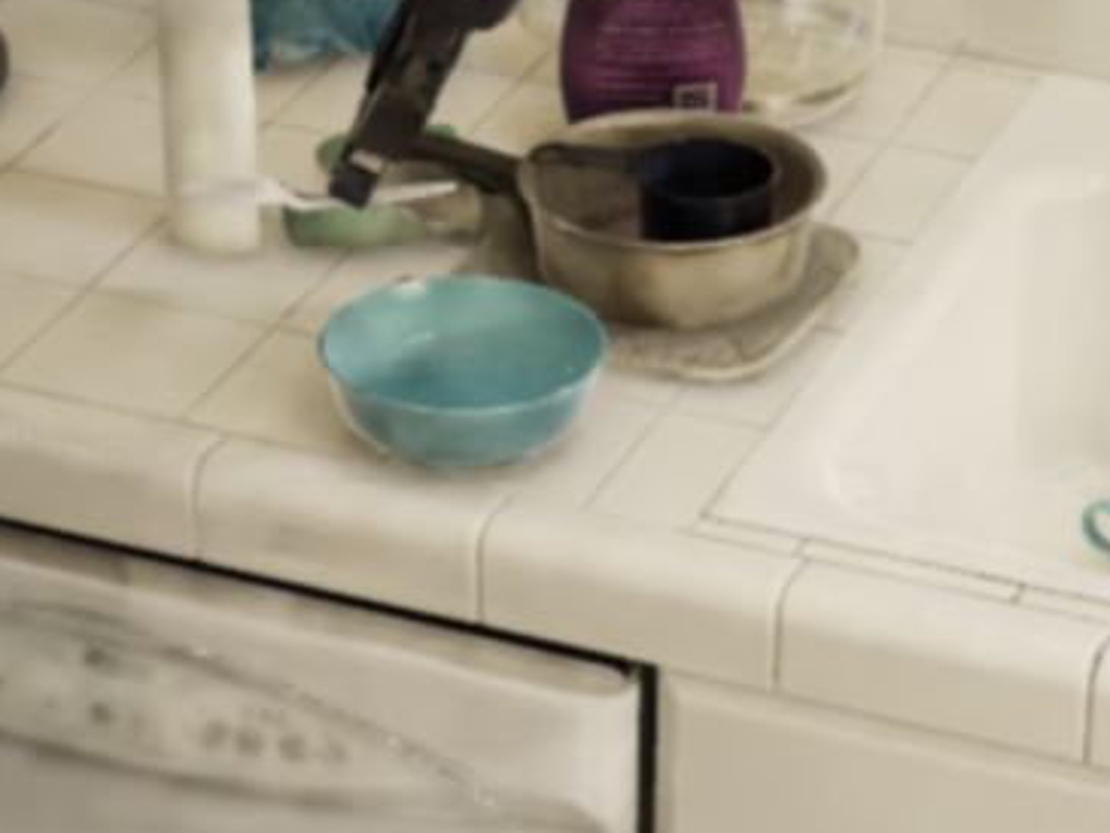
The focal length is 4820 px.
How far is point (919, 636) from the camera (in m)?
2.29
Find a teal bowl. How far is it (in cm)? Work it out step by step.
Location: (506, 354)
Endpoints: (328, 373), (595, 373)
Span in pixels = 595 - 328 = 267 px
True span ≈ 13.3 cm
Depth = focal length * true span / span in pixels = 4820 * 13.3 / 267 = 240.1 cm
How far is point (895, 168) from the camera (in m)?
2.71
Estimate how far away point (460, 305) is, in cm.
250.4
